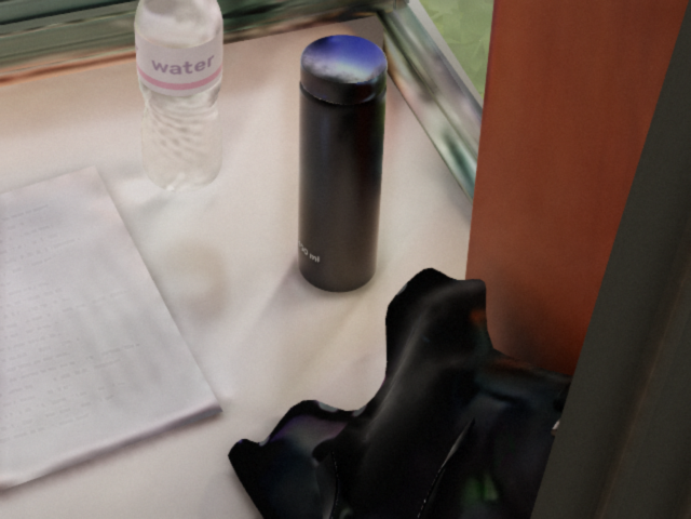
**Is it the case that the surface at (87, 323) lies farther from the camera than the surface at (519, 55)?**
yes

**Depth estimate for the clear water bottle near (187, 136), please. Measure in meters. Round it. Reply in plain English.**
Depth: 1.5 m.

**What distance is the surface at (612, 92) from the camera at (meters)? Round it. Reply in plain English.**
Looks like 1.1 m.

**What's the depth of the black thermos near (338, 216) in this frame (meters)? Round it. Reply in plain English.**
Close to 1.4 m.

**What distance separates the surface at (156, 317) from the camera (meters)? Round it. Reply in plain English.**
Roughly 1.4 m from the viewpoint.

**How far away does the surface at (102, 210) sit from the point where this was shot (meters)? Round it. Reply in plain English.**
Approximately 1.5 m.

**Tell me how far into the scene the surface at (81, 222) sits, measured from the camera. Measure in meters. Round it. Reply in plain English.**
Estimated at 1.5 m.

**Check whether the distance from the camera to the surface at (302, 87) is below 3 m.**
yes

